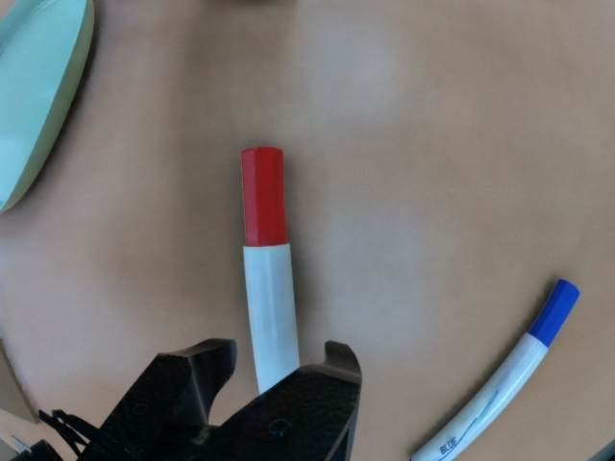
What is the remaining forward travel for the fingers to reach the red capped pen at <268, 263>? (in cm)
1.2 cm
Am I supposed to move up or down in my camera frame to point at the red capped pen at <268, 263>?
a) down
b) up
b)
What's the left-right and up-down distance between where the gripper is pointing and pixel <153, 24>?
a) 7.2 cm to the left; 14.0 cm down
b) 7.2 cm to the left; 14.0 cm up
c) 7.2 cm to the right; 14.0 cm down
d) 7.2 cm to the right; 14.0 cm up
b)
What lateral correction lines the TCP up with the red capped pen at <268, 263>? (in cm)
0.5 cm to the left
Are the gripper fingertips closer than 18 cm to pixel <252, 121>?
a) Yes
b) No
a)
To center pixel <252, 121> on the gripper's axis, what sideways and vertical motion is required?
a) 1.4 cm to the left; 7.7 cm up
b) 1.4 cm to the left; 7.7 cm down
a)
